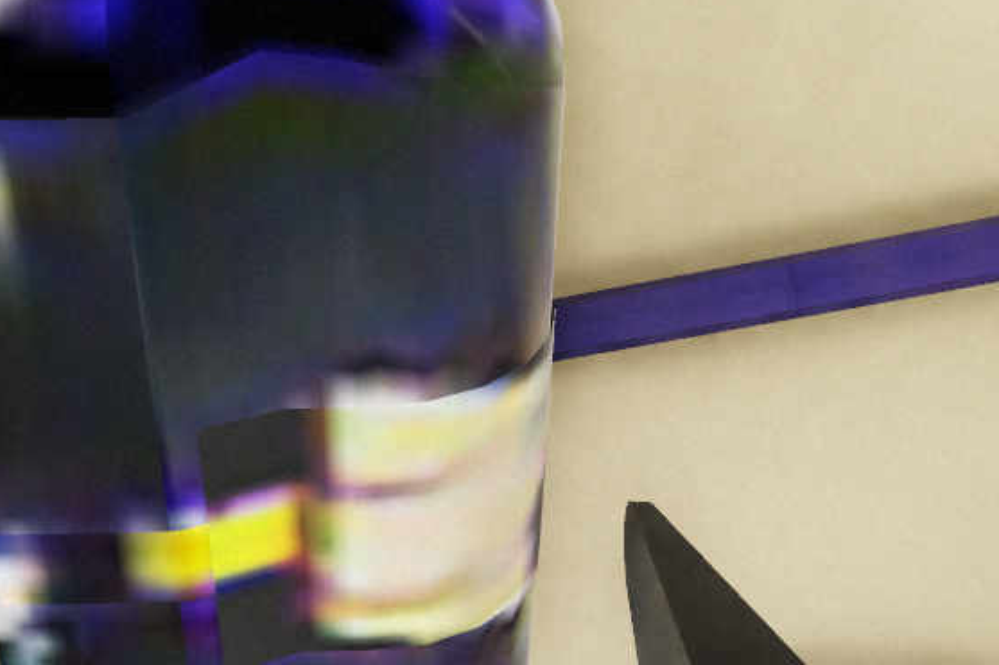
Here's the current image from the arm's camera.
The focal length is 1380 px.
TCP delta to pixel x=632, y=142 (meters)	0.027 to the right / 0.031 up / 0.006 forward
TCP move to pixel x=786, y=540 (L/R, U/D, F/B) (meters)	0.046 to the right / 0.012 down / 0.014 forward
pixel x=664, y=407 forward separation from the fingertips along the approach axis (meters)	0.011
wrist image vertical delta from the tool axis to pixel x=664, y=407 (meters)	0.004 up
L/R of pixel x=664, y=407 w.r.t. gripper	right
